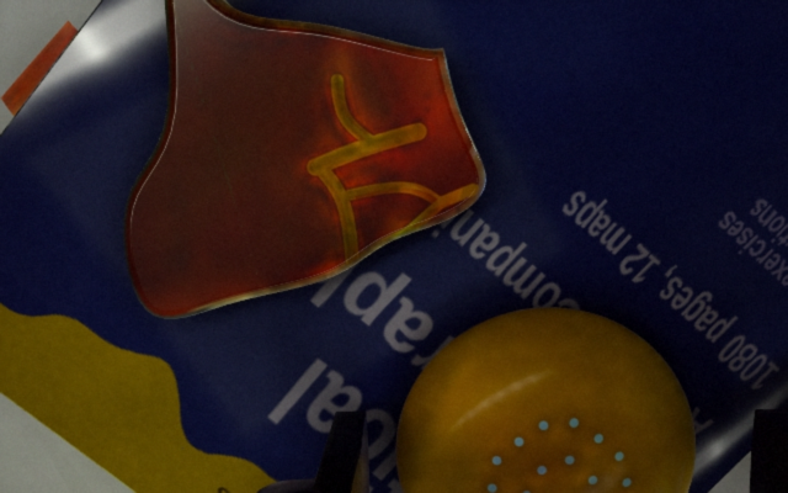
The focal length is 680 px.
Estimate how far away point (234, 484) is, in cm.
16.6
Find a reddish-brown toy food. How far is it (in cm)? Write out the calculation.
Pixel: (331, 123)
Edges: (153, 151), (462, 211)
Size in pixels = √((462 - 153)² + (211 - 151)²) = 315 px
Actual size ≈ 6.4 cm
Depth = focal length · actual size / size in pixels = 680 · 6.4 / 315 = 13.8 cm
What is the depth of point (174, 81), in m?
0.14
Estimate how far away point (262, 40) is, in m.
0.13
